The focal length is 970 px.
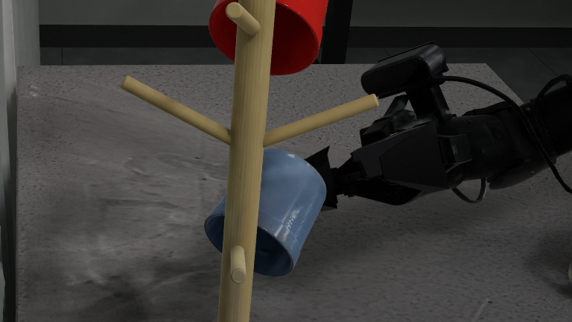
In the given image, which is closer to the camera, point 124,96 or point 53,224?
point 53,224

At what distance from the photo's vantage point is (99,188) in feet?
3.22

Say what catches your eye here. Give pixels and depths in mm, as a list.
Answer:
- wooden mug tree (250,62): 591 mm

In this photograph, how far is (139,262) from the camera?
2.873 feet

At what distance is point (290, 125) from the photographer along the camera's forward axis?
0.62 metres

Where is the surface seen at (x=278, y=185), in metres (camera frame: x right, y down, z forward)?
(-0.005, 0.018, 0.691)

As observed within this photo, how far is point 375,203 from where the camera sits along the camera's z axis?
100.3 centimetres

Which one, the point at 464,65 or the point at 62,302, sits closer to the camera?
the point at 62,302

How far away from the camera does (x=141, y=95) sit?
605 mm

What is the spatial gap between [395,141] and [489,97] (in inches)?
23.25

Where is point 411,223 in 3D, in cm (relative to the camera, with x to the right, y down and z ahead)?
(12.6, 6.3, 97.5)

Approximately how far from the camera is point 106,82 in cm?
120.1

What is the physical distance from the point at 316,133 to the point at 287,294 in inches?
12.46

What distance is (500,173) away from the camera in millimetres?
866

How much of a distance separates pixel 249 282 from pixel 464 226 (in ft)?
1.22

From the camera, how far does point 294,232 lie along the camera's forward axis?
68.6 centimetres

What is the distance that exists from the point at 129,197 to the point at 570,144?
42.8cm

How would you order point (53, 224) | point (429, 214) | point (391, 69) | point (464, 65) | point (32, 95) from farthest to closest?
point (464, 65)
point (32, 95)
point (429, 214)
point (53, 224)
point (391, 69)
